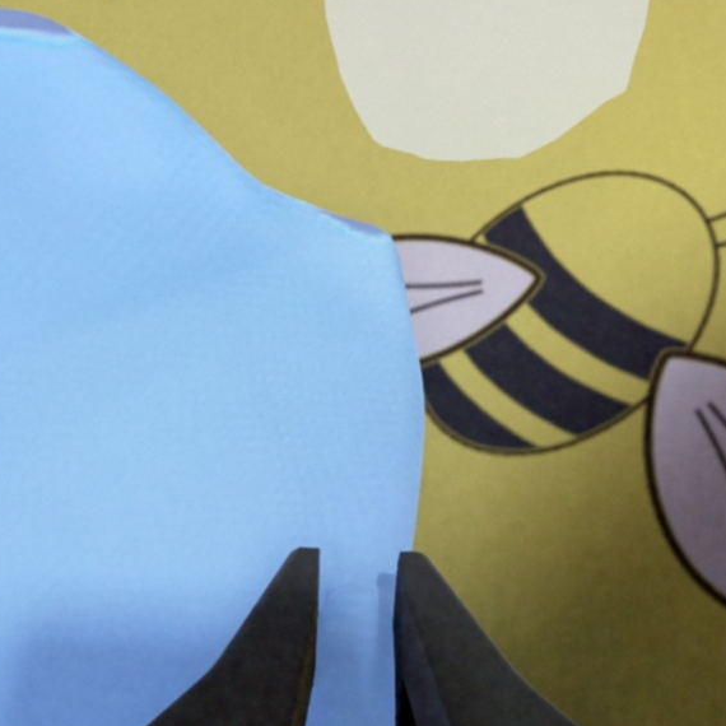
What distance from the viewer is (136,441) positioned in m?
0.133

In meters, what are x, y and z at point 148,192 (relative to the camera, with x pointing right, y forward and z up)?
(-0.032, 0.145, 0.025)

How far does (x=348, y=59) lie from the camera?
0.790 ft

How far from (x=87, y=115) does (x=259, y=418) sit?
0.172 feet

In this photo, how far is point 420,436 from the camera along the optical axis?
0.146 metres

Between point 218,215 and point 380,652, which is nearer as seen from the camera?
point 380,652

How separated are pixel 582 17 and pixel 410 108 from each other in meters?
0.044

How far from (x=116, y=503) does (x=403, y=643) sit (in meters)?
0.046

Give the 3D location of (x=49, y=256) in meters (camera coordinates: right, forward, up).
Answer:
(-0.044, 0.137, 0.015)

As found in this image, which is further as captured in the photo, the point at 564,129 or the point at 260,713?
the point at 564,129

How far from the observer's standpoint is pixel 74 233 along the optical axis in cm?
13.9

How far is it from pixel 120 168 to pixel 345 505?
0.195 feet

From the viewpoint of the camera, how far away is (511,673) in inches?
3.27

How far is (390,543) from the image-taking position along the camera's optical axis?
130 millimetres

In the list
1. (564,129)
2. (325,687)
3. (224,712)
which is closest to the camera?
(224,712)

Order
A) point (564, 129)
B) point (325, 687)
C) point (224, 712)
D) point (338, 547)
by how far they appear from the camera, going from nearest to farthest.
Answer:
1. point (224, 712)
2. point (325, 687)
3. point (338, 547)
4. point (564, 129)

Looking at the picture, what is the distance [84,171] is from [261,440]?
0.047 meters

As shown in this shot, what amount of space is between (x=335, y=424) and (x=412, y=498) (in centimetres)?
1.5

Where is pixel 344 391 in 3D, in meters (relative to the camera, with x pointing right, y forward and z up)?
(-0.003, 0.144, -0.004)

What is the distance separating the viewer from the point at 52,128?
143 mm

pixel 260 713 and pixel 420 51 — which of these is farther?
pixel 420 51

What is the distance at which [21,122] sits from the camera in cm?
14.2

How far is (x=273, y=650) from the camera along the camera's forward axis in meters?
0.085
